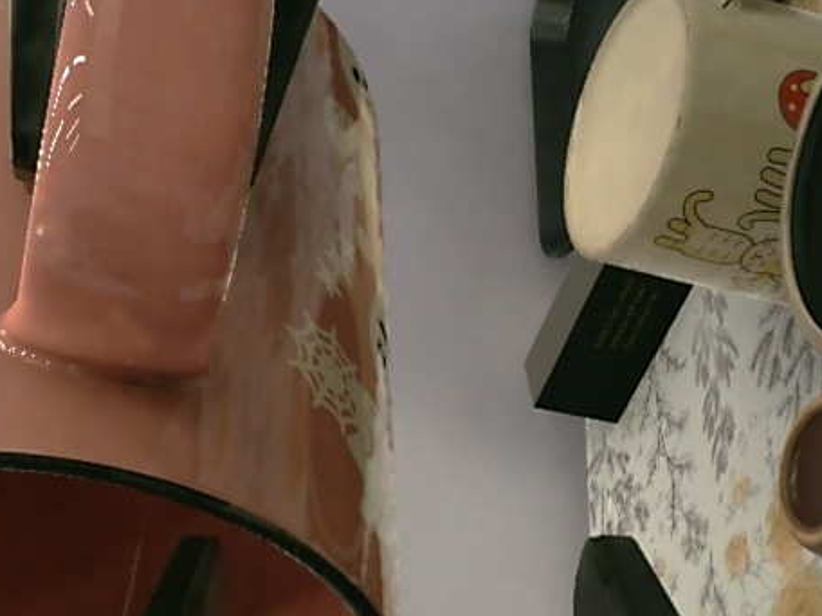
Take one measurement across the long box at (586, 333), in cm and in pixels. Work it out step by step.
Actual size ≈ 5.9 cm
Edge pixels: (546, 314), (650, 363)
Size in the image = sqrt((650 - 546)^2 + (363 - 314)^2) = 115 px
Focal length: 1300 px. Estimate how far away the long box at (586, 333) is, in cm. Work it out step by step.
Depth = focal length * actual size / size in the image = 1300 * 5.9 / 115 = 66.7 cm
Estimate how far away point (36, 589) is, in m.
0.209
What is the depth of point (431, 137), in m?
0.813
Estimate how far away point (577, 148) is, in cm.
50.6
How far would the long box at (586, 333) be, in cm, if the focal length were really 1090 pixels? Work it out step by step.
Depth = focal length * actual size / size in the image = 1090 * 5.9 / 115 = 55.9 cm
